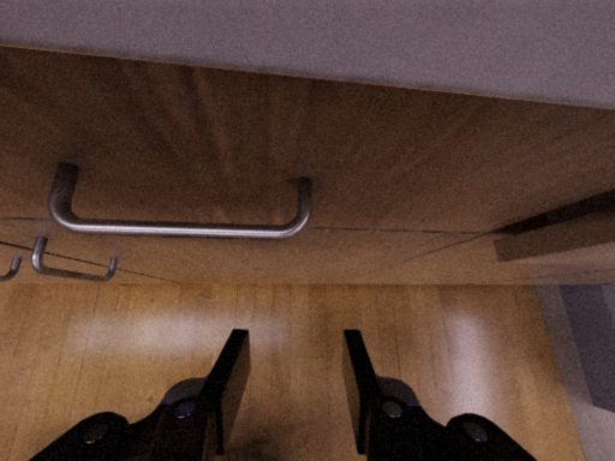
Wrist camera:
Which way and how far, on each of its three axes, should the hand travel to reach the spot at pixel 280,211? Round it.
left: 1 cm, then up: 6 cm, then forward: 6 cm
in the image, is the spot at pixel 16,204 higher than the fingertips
yes
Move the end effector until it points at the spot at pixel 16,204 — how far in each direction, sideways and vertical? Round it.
left: 17 cm, then up: 6 cm
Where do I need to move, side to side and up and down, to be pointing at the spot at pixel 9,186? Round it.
left: 14 cm, then up: 7 cm
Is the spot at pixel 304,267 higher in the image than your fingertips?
yes
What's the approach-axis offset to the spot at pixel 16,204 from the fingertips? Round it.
about 4 cm
